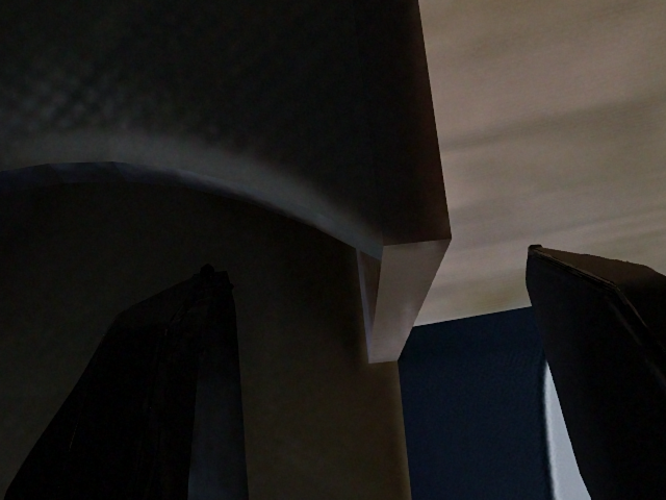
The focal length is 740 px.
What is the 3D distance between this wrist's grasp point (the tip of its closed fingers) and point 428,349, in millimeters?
1194

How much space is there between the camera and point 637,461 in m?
0.073

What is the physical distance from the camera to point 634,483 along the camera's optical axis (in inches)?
2.91

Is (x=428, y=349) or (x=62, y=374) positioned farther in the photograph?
(x=428, y=349)

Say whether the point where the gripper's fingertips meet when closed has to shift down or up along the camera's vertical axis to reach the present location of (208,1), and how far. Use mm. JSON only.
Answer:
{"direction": "up", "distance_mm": 30}

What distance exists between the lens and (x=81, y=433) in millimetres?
64

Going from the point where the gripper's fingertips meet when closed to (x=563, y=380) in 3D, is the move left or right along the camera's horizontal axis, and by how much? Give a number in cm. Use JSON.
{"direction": "right", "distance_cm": 2.3}

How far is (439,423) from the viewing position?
4.048 feet

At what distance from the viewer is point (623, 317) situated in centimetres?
7.4

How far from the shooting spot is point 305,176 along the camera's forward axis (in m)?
0.077

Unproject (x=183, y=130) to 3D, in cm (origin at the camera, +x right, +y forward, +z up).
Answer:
(-1.6, 7.9, 1.3)

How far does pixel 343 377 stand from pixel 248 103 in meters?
0.054

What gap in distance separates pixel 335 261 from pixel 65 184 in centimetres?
4.7

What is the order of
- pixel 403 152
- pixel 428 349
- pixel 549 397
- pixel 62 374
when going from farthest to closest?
1. pixel 428 349
2. pixel 549 397
3. pixel 62 374
4. pixel 403 152

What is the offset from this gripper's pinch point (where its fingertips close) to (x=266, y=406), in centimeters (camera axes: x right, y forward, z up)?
(-1.6, 0.8, -2.1)

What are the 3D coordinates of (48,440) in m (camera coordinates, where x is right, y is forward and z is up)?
(-0.028, 0.072, -0.019)

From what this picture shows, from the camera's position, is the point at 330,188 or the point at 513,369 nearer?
the point at 330,188

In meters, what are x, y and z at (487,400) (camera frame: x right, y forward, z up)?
(0.257, 1.227, -0.250)

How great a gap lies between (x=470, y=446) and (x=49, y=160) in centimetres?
120.7

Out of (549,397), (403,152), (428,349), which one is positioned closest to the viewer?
(403,152)

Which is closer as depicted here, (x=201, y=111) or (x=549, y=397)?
(x=201, y=111)

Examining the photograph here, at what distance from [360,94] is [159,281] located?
0.189ft

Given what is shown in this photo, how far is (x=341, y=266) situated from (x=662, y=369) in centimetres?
6.1

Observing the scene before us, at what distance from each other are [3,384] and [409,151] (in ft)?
0.262

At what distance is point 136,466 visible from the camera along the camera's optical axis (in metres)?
0.060

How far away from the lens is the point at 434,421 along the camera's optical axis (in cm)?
123.7

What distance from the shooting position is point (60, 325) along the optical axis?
0.390ft
